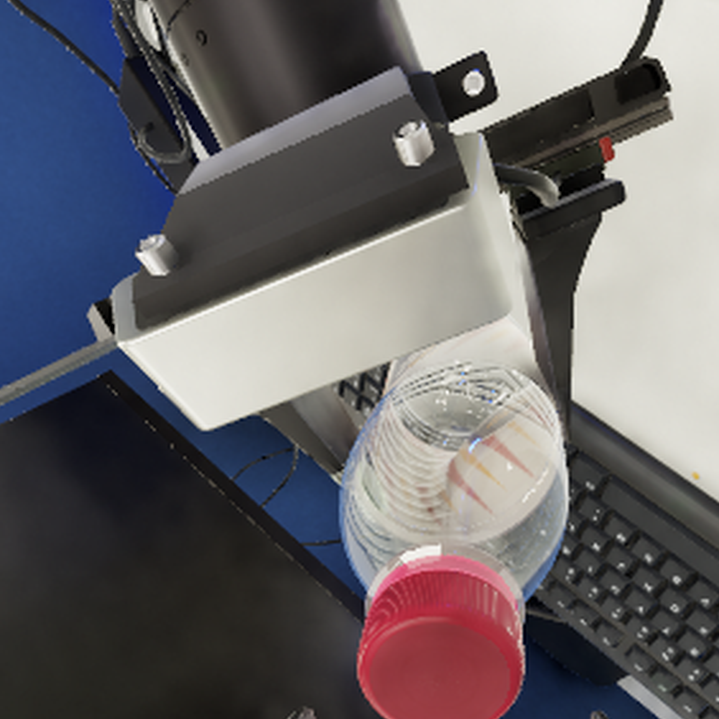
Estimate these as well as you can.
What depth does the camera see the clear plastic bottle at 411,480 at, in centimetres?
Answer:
around 14.0 centimetres
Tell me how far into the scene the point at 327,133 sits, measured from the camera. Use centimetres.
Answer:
around 13.0 centimetres
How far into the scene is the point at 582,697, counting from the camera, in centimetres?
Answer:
around 46.9 centimetres
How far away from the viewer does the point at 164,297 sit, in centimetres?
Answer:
around 11.5 centimetres
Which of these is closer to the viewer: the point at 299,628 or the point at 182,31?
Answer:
the point at 182,31
